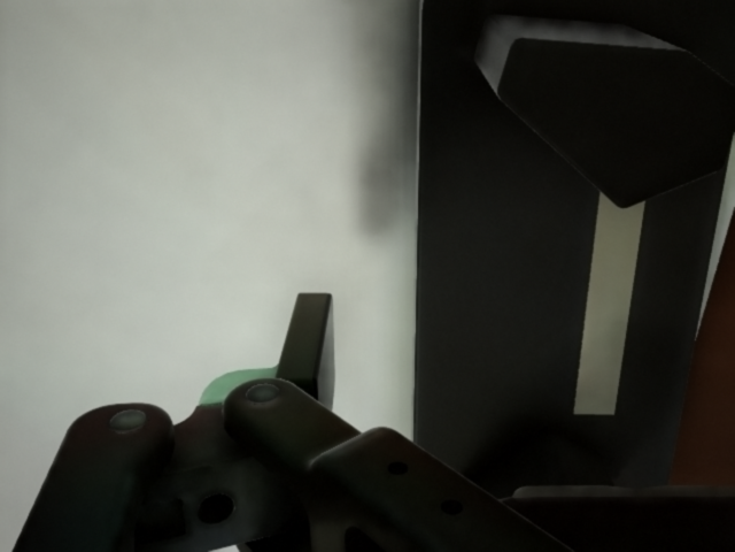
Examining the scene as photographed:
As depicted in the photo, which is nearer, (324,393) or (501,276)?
(324,393)

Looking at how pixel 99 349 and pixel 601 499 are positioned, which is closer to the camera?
pixel 601 499

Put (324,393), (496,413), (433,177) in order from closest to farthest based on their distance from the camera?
(324,393) < (433,177) < (496,413)

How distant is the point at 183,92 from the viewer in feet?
0.54

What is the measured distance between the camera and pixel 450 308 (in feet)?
0.55

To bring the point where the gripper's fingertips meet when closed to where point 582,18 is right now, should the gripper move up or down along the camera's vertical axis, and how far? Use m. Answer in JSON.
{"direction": "up", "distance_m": 0.053}

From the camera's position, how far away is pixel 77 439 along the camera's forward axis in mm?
104

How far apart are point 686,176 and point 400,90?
0.07 metres

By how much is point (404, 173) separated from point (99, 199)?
0.07 m

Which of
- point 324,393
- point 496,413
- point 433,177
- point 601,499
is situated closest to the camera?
point 601,499

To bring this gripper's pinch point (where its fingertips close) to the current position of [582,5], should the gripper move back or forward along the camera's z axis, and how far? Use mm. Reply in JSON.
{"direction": "back", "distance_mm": 29}

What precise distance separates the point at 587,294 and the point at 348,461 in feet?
0.29

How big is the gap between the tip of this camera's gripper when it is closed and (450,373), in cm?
2.3

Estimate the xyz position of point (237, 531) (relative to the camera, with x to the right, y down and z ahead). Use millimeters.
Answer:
(-19, 37, 114)

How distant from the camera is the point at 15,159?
17.1 cm

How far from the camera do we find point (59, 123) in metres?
0.17

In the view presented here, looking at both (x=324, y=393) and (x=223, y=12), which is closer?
(x=324, y=393)

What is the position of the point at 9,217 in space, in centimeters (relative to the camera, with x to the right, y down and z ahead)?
(-8.1, -1.3, 17.6)

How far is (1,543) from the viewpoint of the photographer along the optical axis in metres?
0.21

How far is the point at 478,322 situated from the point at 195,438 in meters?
0.07

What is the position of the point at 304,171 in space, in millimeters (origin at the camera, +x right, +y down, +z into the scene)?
(-14, -23, 170)

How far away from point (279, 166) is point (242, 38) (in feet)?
0.09

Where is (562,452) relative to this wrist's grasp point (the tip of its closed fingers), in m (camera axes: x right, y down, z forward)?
(0.007, 0.032, 0.001)

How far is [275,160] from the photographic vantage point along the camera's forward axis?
16.9cm

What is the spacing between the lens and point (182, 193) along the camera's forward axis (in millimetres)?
173

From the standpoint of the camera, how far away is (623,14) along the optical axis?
0.467ft

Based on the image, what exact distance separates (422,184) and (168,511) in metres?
0.08
